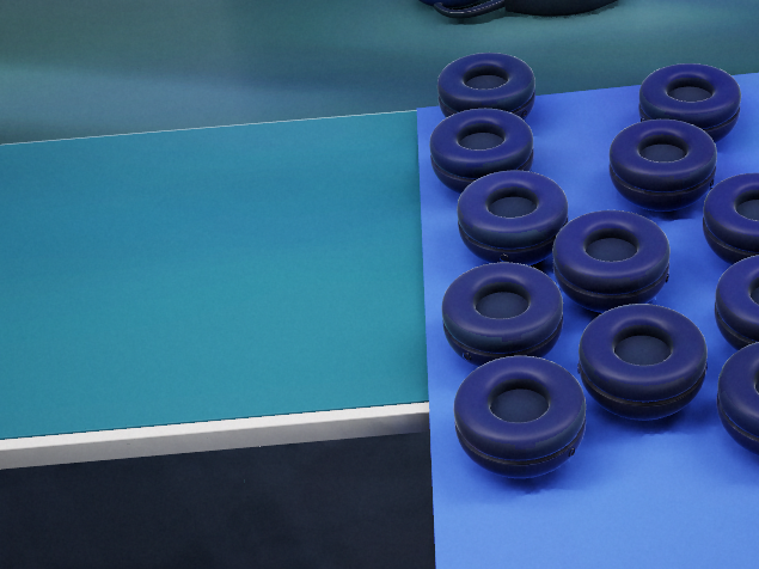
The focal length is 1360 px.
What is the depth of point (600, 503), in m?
0.815
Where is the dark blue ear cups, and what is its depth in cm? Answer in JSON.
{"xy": [503, 422], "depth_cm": 81.0}
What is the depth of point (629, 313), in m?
0.878
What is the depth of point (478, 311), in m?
0.908
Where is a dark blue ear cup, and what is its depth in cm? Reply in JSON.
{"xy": [654, 369], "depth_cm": 83.6}
